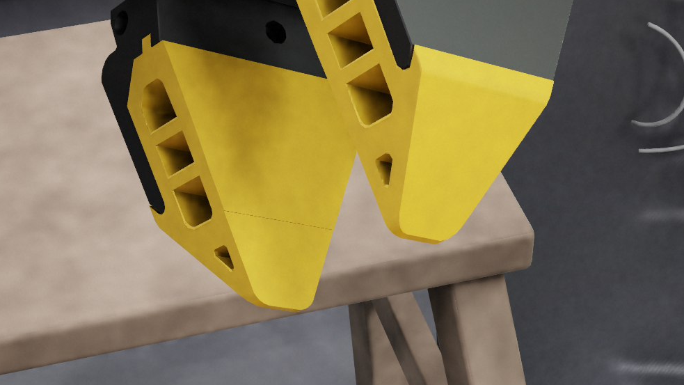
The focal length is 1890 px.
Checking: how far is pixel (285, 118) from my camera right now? 42.6 cm.
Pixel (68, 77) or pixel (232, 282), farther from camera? Pixel (68, 77).
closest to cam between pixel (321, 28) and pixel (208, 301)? Pixel (321, 28).
